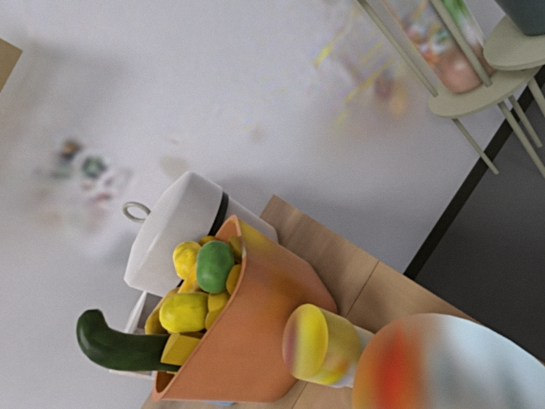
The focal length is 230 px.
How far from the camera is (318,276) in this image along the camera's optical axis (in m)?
0.379

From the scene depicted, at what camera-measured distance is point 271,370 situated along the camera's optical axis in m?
0.283

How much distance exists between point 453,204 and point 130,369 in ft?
3.797

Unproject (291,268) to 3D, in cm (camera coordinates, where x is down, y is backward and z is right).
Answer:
(8.6, -31.4, 2.6)

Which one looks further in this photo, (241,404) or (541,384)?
(241,404)

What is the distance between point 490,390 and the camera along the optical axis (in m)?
0.110

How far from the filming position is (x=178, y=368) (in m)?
0.257

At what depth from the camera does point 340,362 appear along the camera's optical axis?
198mm

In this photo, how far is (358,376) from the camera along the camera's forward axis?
0.161m

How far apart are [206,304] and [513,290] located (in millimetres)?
989

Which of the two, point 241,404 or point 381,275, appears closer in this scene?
point 381,275

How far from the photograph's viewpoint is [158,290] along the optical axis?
1.348 feet

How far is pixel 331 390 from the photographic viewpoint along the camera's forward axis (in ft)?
0.888

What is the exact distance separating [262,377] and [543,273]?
0.936 metres

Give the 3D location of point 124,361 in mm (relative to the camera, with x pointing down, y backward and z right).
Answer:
(158, -233, -149)

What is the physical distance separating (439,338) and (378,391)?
0.168 feet
